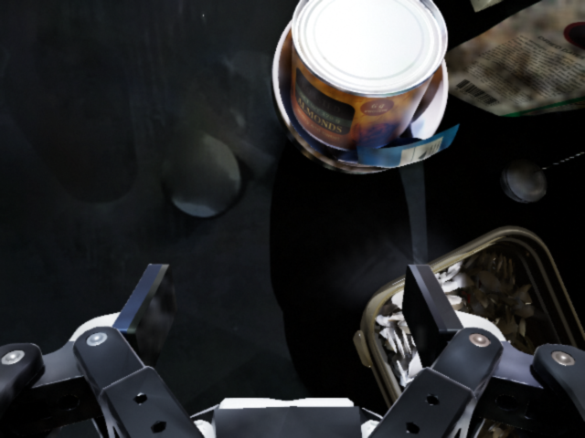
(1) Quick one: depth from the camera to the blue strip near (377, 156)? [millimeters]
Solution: Estimated at 250mm.
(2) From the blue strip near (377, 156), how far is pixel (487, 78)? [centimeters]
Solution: About 12.0cm apart.
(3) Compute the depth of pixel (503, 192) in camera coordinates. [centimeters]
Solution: Looks like 35.0cm.
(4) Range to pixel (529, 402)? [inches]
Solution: Approximately 4.2in.
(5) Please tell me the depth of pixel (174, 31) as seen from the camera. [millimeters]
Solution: I'd say 305mm.
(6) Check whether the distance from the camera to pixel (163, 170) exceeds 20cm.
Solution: yes
